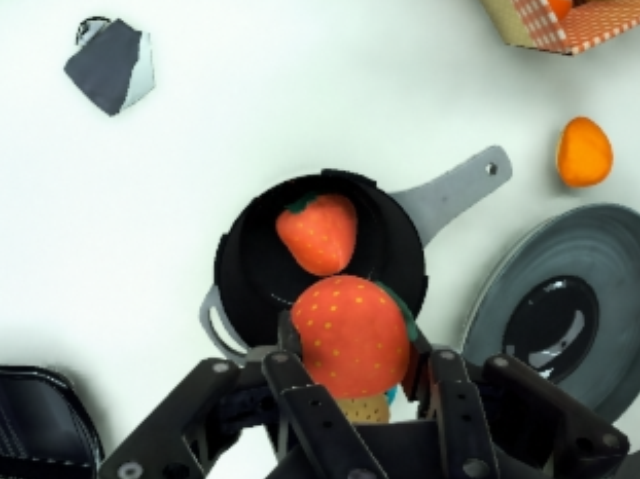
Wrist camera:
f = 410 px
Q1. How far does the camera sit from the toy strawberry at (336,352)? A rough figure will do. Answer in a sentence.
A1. From where the picture was taken, the toy strawberry at (336,352) is about 14 cm away.

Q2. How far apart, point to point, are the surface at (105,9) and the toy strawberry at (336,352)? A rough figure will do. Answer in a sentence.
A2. The surface at (105,9) and the toy strawberry at (336,352) are 28 cm apart.

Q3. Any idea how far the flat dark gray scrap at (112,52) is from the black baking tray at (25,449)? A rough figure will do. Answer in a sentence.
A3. The Euclidean distance from the flat dark gray scrap at (112,52) to the black baking tray at (25,449) measures 40 cm.

